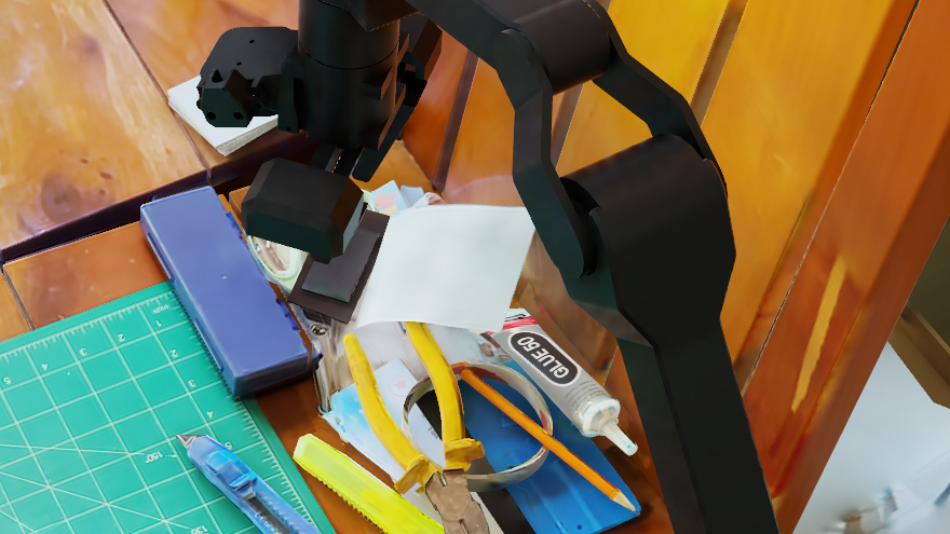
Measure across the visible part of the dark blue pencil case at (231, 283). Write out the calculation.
Physical span ≈ 5.2 cm
Edges: (186, 309), (259, 268)
Span in the image = sqrt((259 - 186)^2 + (309 - 268)^2) = 84 px
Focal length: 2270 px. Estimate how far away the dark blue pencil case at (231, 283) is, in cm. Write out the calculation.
Depth = focal length * physical span / span in the image = 2270 * 5.2 / 84 = 140.5 cm
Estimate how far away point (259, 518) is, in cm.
130.0
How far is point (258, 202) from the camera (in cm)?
126.8
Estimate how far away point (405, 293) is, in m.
1.376
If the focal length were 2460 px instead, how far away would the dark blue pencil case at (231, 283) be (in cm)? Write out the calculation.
Depth = focal length * physical span / span in the image = 2460 * 5.2 / 84 = 152.3 cm
